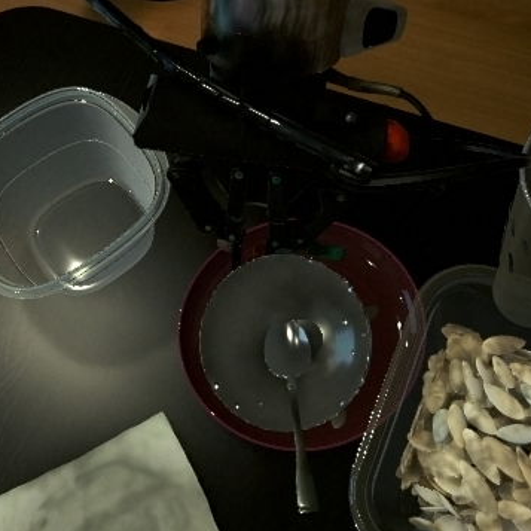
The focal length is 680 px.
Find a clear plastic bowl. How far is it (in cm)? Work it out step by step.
Location: (54, 179)
Edge pixels: (1, 118), (112, 279)
Size in pixels = √((112 - 1)² + (279 - 118)²) = 196 px
Actual size ≈ 15.6 cm
Distance from the camera = focal length × actual size / size in pixels = 680 × 15.6 / 196 = 54.1 cm
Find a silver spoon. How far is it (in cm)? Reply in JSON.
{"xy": [293, 363], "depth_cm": 50.4}
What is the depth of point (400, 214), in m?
0.560
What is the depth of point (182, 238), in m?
0.580
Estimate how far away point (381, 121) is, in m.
0.354
